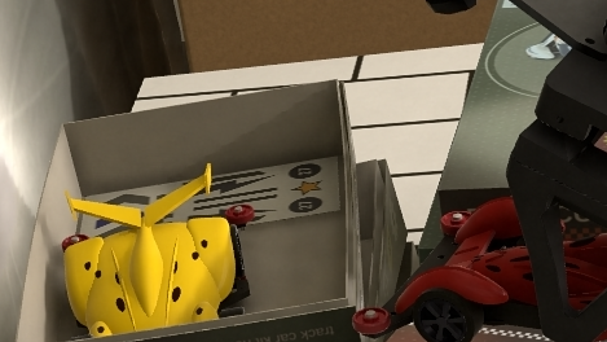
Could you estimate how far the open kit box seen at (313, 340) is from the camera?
Close to 96.9 centimetres.

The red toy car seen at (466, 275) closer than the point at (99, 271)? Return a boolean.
True

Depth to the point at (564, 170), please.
It's 77.1 centimetres away.

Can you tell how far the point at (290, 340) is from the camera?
Around 96.9 centimetres.

